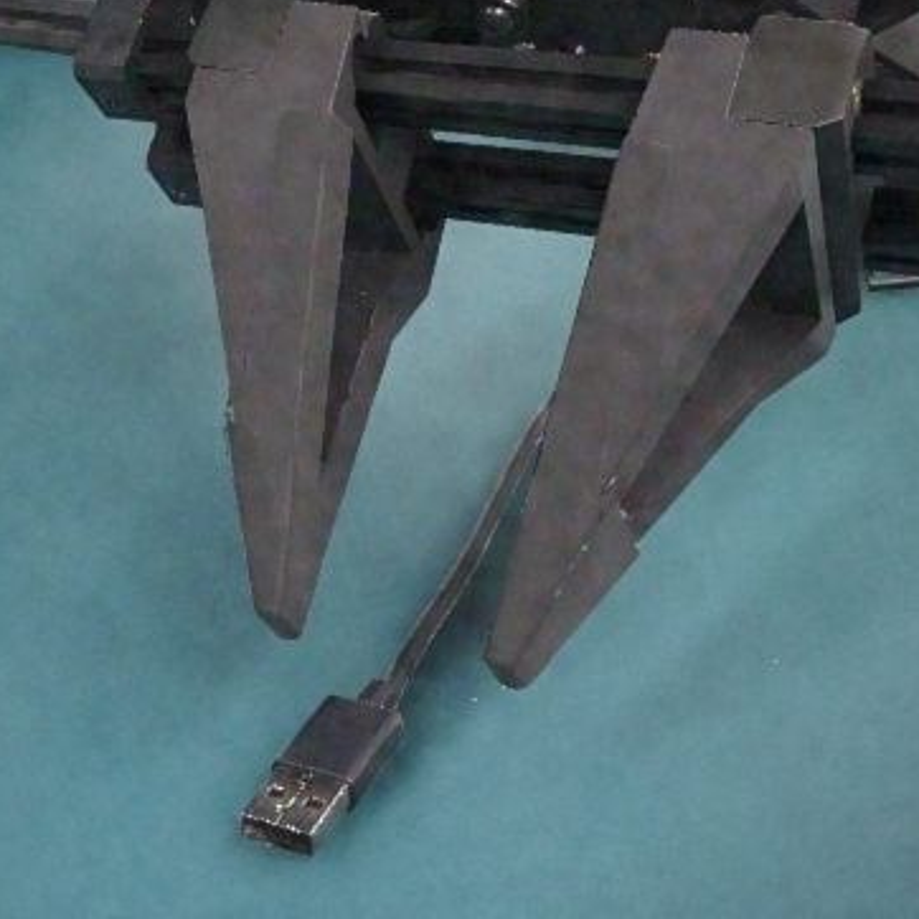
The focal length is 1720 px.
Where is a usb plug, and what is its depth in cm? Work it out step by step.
Location: (293, 803)
Opposite edges: (292, 741), (362, 794)
Size in the image = √((362 − 292)² + (794 − 741)²) = 88 px
Real size ≈ 1.4 cm
Depth = focal length × real size / size in the image = 1720 × 1.4 / 88 = 27.4 cm
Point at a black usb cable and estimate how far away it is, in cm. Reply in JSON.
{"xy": [407, 661], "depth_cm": 28.7}
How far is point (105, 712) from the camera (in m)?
0.285
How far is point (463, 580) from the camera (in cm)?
31.0
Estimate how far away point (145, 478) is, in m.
0.355
